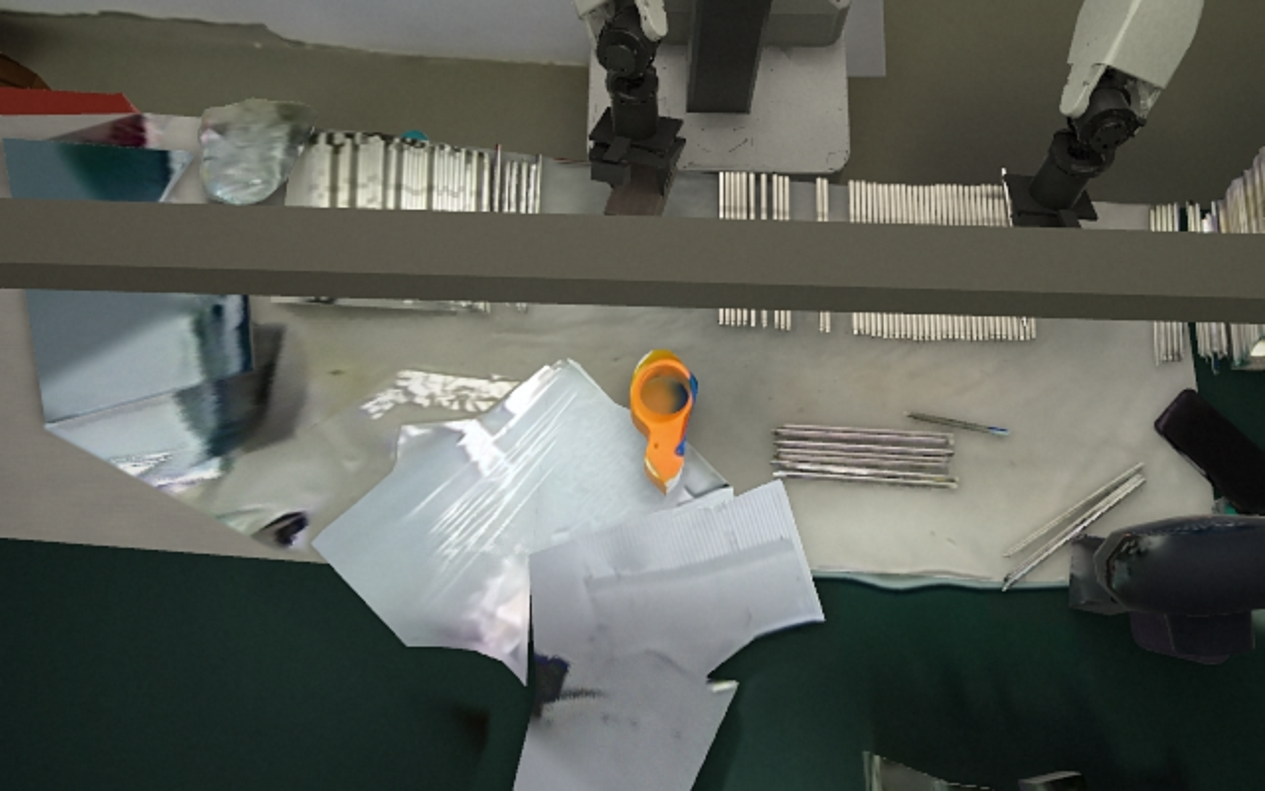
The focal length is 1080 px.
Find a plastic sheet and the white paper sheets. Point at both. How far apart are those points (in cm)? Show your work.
Plastic sheet: pixel (425, 517), depth ≈ 137.3 cm
White paper sheets: pixel (605, 645), depth ≈ 131.7 cm
Difference across the image ≈ 27.5 cm
Depth difference = 137.3 − 131.7 = 5.6 cm
Total distance = √(difference across the image² + depth difference²) = √(27.5² + 5.6²) = 28.1 cm
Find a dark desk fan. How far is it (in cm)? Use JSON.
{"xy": [1192, 592], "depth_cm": 115.3}
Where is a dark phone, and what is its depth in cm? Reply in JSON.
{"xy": [1216, 432], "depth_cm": 140.3}
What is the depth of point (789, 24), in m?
2.043
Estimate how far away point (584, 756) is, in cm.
127.0
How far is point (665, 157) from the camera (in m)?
1.328
